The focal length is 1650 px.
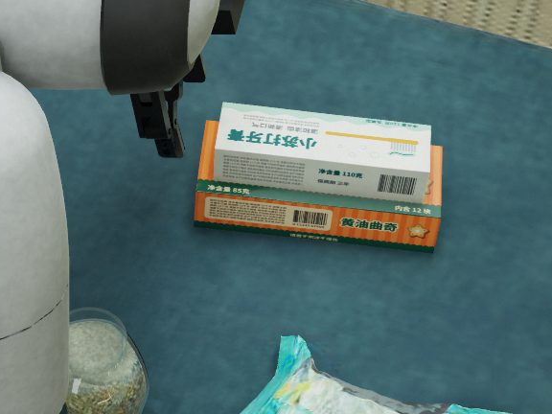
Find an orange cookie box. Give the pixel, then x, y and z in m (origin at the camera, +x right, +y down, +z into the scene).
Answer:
[374,217], at (0.088, 0.009, 1.484)

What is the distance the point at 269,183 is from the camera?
148.3 centimetres

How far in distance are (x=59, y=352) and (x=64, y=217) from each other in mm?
70

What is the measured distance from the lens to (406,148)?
1.471 metres

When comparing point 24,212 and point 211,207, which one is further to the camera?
point 211,207

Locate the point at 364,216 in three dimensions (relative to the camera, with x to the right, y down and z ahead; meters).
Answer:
(0.080, 0.008, 1.484)

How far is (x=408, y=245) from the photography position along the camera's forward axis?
4.953ft

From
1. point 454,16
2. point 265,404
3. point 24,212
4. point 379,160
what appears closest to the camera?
point 24,212

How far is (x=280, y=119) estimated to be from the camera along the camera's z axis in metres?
1.484

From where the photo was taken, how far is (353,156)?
1459mm

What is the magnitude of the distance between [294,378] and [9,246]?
0.663 metres

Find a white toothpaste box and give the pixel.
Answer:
(354, 172)

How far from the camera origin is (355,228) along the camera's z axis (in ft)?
4.915

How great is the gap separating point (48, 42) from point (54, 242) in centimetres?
9.2

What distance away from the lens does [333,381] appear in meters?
1.369

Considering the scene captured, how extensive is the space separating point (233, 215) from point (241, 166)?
5.2cm

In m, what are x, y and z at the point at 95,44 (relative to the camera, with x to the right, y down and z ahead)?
(-0.082, -0.074, 0.753)

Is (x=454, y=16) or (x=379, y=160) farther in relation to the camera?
(x=454, y=16)

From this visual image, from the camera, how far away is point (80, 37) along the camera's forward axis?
75.0cm
